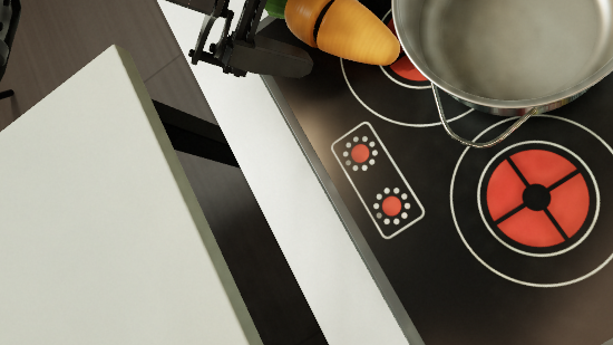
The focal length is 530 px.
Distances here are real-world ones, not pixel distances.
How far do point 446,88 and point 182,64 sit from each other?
905 millimetres

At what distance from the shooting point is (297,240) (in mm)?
327

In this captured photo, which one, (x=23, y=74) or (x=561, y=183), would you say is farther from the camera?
(x=23, y=74)

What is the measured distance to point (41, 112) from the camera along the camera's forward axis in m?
0.587

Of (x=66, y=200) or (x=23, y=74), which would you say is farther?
(x=23, y=74)

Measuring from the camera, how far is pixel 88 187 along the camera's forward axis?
547mm

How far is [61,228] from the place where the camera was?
0.552m

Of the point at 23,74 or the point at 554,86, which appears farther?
the point at 23,74

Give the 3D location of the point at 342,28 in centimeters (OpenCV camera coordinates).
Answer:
(2.1, -8.2, 29.3)

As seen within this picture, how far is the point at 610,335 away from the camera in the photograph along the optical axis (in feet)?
0.829

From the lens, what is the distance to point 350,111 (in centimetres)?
32.0

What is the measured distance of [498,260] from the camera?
0.907 feet

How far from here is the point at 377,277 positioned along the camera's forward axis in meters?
0.302

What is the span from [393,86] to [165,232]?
284mm

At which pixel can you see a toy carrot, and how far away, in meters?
(357,40), 0.293 meters

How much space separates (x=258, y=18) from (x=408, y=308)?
17.9 cm

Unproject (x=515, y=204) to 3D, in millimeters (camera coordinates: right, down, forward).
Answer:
(112, 17, 276)

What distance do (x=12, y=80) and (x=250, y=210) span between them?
0.693 m
